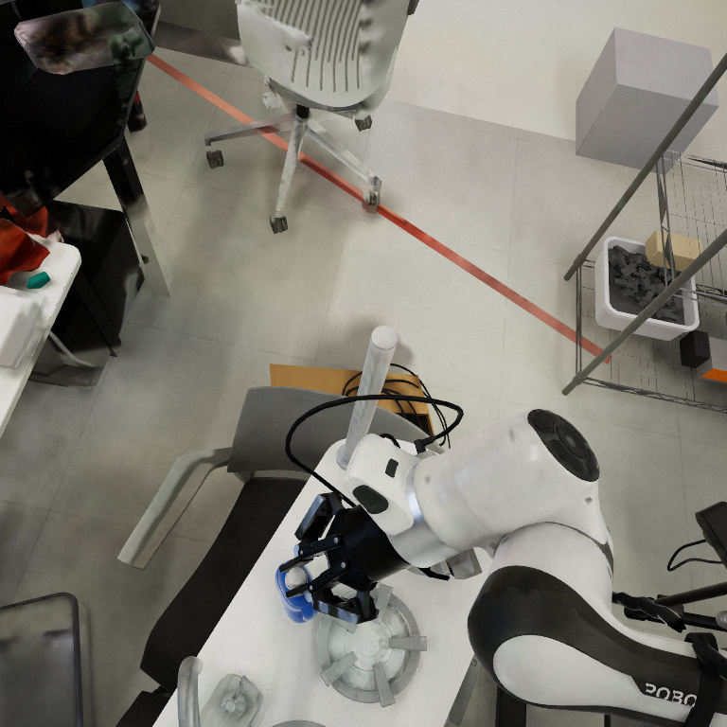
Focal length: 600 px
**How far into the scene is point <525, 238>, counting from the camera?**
around 2.3 m

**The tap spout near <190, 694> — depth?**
around 0.6 m

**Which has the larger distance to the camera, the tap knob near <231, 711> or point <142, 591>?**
point <142, 591>

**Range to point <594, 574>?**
around 0.5 m

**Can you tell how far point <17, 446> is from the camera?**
around 1.7 m

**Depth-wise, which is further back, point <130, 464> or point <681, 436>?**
point <681, 436>

